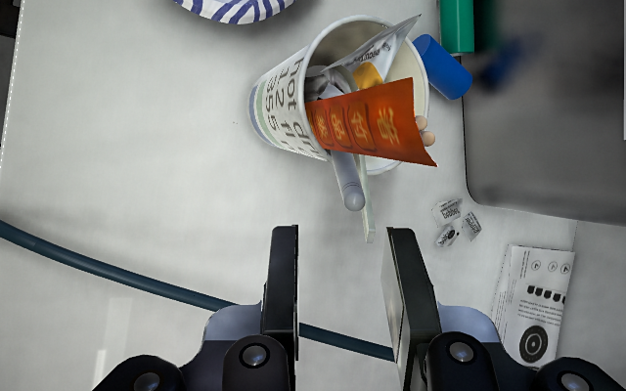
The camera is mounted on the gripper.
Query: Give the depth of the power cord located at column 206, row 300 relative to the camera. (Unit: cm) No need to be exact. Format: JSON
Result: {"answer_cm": 28}
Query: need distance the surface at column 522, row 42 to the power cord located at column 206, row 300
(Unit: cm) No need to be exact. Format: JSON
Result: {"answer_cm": 32}
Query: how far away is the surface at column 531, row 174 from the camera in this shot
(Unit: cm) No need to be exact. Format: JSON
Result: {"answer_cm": 39}
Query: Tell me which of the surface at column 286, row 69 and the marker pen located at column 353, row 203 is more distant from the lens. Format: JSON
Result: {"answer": "surface at column 286, row 69"}
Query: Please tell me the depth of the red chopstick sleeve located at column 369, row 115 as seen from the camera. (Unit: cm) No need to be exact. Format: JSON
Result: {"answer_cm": 16}
